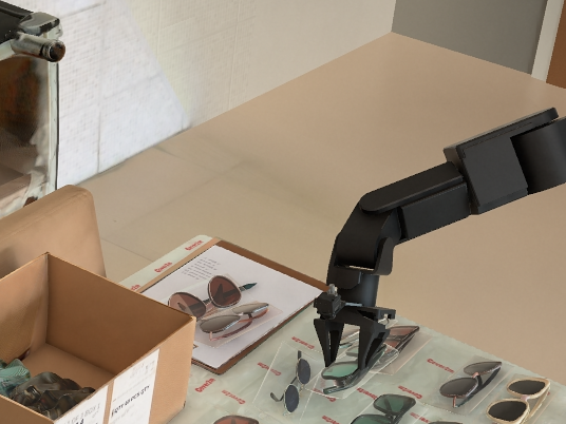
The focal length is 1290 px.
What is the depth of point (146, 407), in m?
1.712
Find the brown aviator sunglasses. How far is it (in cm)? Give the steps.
Location: (203, 295)
Endpoints: (200, 281), (212, 314)
Size in pixels = √((212 − 200)² + (314 − 281)²) = 35 px
Real size ≈ 5.7 cm
Distance = focal length × real size / size in pixels = 1290 × 5.7 / 35 = 210.1 cm
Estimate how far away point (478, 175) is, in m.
1.822
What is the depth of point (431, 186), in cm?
182.1
